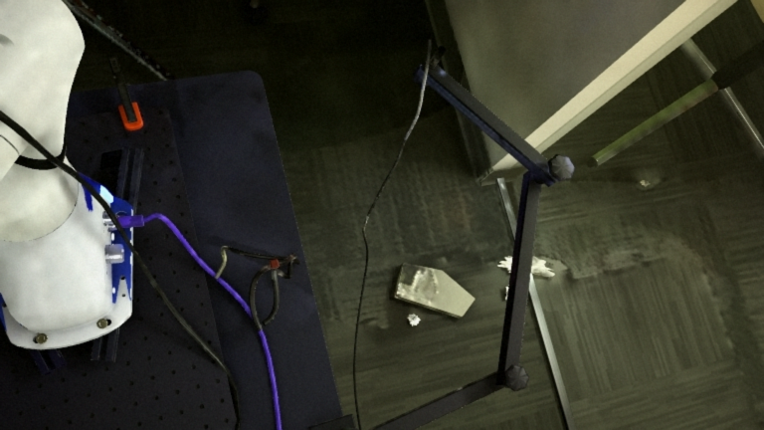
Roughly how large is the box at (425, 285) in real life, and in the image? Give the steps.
True span ≈ 21.8 cm
Edges: (398, 277), (473, 301)
Span in the image = sqrt((473 - 398)^2 + (301 - 277)^2) = 79 px
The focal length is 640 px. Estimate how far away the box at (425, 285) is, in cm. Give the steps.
Distance = focal length * true span / span in the image = 640 * 21.8 / 79 = 176.6 cm
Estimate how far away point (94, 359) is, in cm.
78.0
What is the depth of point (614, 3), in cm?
120.7
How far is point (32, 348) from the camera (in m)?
0.766
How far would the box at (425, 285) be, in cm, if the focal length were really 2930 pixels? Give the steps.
Distance = focal length * true span / span in the image = 2930 * 21.8 / 79 = 808.5 cm
